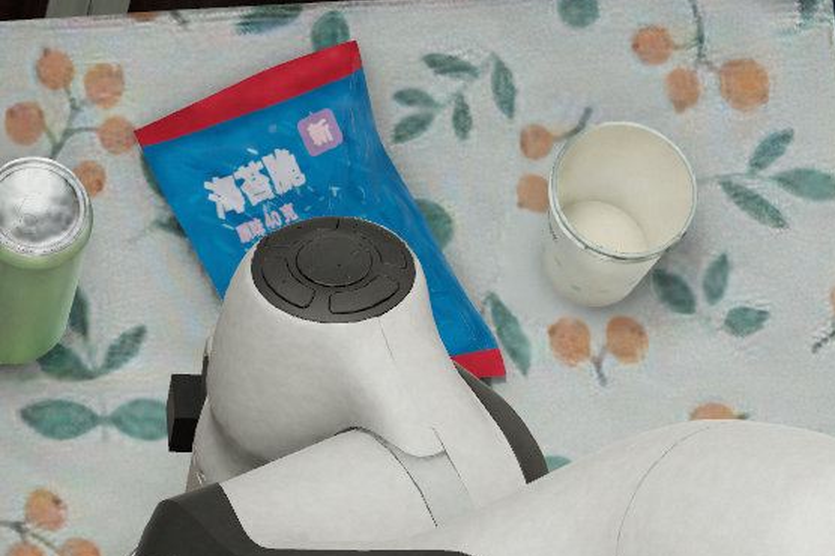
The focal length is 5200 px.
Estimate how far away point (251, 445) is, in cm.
220.6
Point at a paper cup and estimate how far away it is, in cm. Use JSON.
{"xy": [640, 190], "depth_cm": 257.7}
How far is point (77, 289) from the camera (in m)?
2.53
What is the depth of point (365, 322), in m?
2.15
